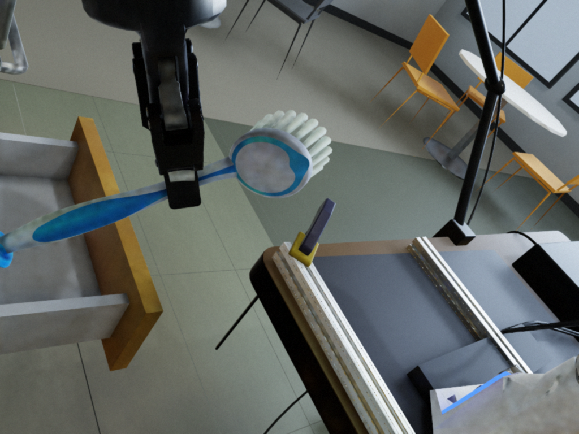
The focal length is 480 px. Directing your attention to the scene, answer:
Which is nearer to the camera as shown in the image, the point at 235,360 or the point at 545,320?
the point at 545,320

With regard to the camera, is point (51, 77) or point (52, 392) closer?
point (52, 392)

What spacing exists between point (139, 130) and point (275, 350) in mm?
1121

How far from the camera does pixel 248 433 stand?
52.88 inches

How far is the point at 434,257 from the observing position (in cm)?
66.7

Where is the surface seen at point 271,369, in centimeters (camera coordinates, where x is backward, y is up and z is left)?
(-154.0, -49.5, 5.9)

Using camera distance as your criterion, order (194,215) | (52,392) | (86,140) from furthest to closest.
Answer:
(194,215) → (52,392) → (86,140)

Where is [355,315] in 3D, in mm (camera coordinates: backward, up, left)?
(-525, -109, -73)

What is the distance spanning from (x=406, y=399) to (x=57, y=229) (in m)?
0.357

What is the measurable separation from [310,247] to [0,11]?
663 mm

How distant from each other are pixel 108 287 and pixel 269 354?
113.3 centimetres

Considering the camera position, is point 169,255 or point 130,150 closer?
point 169,255

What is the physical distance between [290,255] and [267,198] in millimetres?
1732

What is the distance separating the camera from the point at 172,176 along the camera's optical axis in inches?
11.88

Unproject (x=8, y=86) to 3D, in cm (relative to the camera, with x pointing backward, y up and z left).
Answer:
(-181.6, 49.7, 107.1)

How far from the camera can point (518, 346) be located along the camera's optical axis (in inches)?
24.72

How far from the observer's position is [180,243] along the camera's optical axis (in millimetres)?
1719

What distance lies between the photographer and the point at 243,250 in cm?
187.4

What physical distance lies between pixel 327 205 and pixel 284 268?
88 mm

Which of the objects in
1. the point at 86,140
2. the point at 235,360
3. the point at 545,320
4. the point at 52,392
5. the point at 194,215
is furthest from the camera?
the point at 194,215

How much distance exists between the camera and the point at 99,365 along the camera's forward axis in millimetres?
1253

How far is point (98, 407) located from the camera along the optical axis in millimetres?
1177

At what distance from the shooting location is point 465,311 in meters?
0.627
